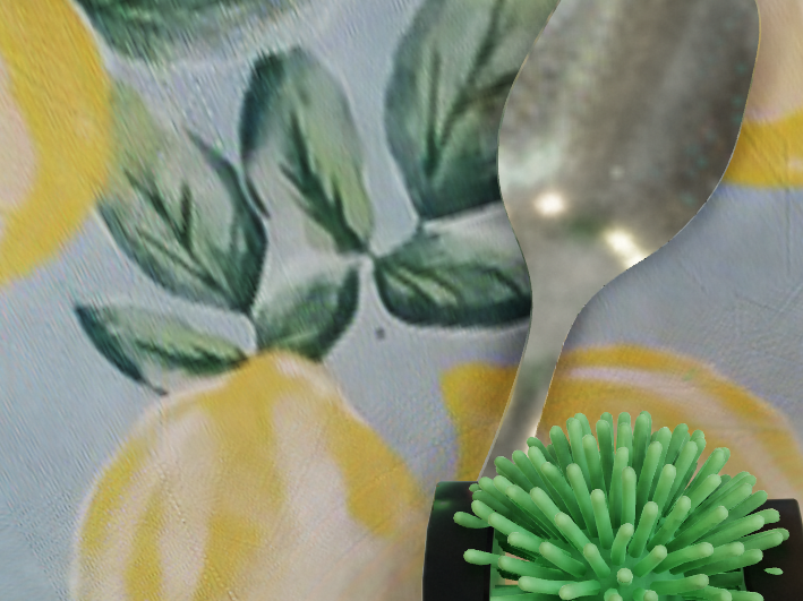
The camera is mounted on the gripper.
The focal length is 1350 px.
- Could you tell me how far to the left or right the silver spoon at (590, 172) is from the fingers? (Unit: millimeters)
- Left by 2 mm
- I need the approach-axis distance from the fingertips to the silver spoon at (590, 172). (Unit: millimeters)
- 88 mm
